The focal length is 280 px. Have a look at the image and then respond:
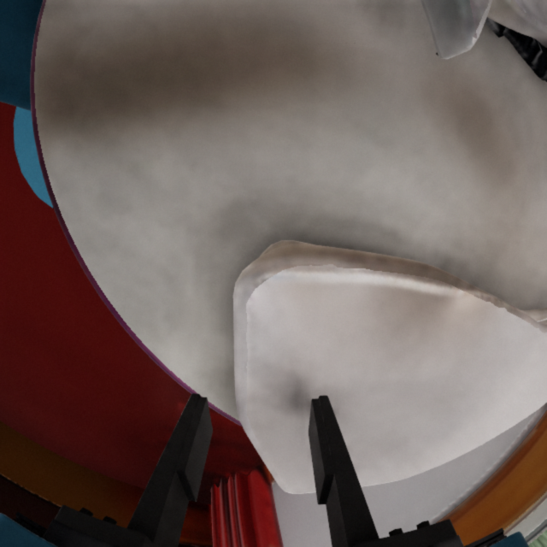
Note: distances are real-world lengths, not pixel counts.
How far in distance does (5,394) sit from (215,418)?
1.171m

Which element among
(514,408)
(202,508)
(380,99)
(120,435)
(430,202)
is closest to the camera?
(380,99)

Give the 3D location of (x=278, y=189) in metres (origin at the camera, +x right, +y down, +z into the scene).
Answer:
(0.002, -0.038, 0.122)

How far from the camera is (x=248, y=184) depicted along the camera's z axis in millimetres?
119

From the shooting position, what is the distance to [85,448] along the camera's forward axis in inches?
41.11

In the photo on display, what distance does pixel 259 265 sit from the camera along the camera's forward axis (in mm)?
105

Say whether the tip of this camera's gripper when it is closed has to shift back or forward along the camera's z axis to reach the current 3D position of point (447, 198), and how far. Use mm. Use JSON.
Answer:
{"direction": "forward", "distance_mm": 23}

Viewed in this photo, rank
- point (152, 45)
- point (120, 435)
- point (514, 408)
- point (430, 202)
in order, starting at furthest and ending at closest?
point (120, 435) → point (514, 408) → point (430, 202) → point (152, 45)

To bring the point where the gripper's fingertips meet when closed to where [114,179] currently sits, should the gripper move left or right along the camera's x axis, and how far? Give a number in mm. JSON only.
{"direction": "left", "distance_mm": 65}

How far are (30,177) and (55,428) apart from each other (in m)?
1.292

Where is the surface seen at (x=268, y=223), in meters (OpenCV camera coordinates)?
(-0.002, -0.023, 0.126)

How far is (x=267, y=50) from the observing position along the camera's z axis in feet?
0.330

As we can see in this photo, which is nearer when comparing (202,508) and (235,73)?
(235,73)

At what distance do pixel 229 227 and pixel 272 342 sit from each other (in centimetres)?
5.4

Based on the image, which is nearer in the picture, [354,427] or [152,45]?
[152,45]

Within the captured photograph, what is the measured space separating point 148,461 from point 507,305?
1.580 metres

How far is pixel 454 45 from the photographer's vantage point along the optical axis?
0.074 meters

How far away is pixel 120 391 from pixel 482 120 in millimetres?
1284

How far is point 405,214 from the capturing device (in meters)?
0.136

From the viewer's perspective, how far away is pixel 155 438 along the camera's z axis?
1.073 meters

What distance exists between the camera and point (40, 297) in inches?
31.55

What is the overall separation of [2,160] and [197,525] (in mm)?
2036

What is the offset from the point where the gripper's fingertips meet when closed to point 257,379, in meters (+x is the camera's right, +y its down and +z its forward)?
(-0.001, -0.019, 0.000)

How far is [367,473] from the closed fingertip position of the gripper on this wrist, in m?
0.113

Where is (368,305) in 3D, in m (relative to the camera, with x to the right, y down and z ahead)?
(0.040, 0.014, 0.113)

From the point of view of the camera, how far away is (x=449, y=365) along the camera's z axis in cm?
13.1
